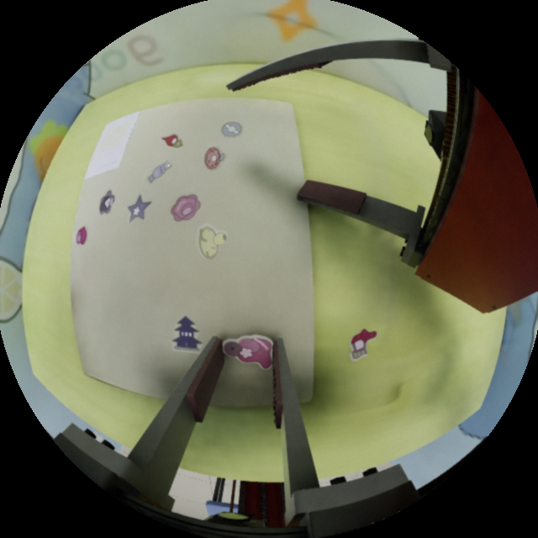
**Question:** How far is the pink wavy-edged sticker near (186, 201) from me, looking through this camera?
[1] 821 millimeters
[2] 251 millimeters
[3] 454 millimeters
[4] 139 millimeters
**Answer:** 4

**Question:** left shift needed to align gripper with the dark purple sticker near (188, 330)?
[1] Yes
[2] No
**Answer:** 1

**Question:** Homework: in the wrist camera image, how far above or below the gripper axis is the doughnut sticker near (218, 157)?
[1] 148 millimeters down
[2] 148 millimeters up
**Answer:** 2

